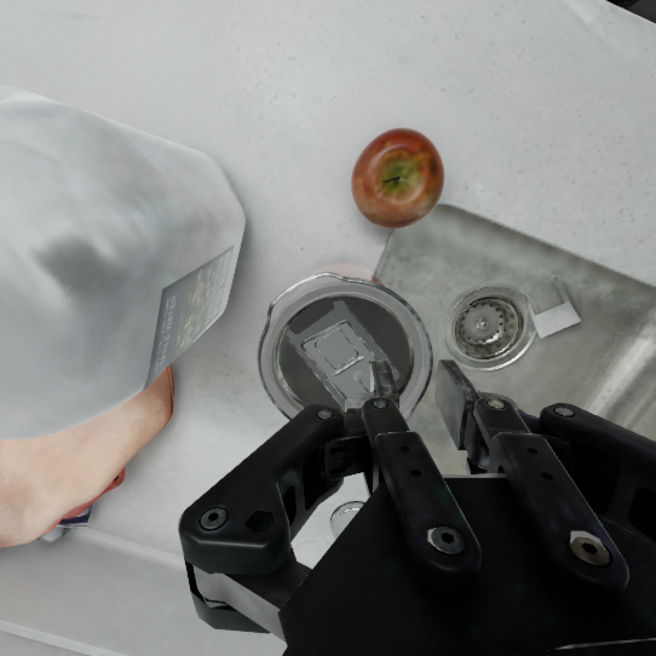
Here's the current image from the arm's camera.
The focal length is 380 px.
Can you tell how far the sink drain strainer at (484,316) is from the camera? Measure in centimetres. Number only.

52.2

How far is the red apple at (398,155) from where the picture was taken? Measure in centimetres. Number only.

24.9

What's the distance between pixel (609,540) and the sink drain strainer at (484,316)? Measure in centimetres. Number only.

48.5

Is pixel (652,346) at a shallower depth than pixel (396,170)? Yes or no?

No

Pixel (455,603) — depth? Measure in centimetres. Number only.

6.3

